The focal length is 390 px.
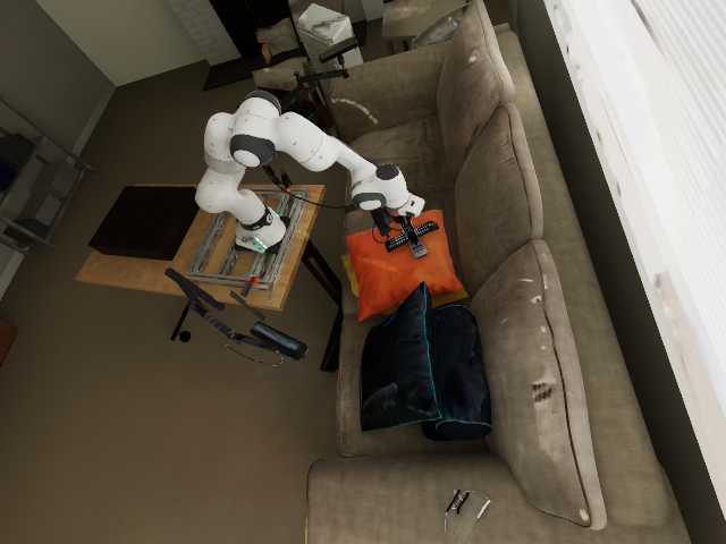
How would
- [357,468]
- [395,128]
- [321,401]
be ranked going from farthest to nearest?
[395,128], [321,401], [357,468]

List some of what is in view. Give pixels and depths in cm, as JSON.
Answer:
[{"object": "dark blue pillow", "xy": [405, 336], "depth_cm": 122.4}, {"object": "dark blue bolster cushion", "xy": [461, 388], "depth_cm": 110.9}]

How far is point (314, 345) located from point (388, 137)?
1.23 metres

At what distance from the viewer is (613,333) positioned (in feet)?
3.63

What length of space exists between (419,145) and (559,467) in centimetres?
161.0

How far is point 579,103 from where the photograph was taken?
1.70 meters

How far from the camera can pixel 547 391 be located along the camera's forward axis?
0.97 meters

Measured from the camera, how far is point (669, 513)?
2.927 feet

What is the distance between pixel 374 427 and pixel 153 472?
1.55 meters

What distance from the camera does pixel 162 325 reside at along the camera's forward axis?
2.64m

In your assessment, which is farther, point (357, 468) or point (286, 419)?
point (286, 419)

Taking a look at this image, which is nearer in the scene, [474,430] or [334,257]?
[474,430]

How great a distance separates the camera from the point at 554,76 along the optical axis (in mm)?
2065

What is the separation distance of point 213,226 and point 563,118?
70.36 inches

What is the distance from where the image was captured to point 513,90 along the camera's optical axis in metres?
1.44

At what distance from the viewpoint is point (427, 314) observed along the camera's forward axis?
4.165 ft

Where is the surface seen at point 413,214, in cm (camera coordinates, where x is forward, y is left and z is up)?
(129.5, -16.6, 18.9)

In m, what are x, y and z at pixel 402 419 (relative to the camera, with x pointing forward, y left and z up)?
(1.198, -0.119, -0.451)
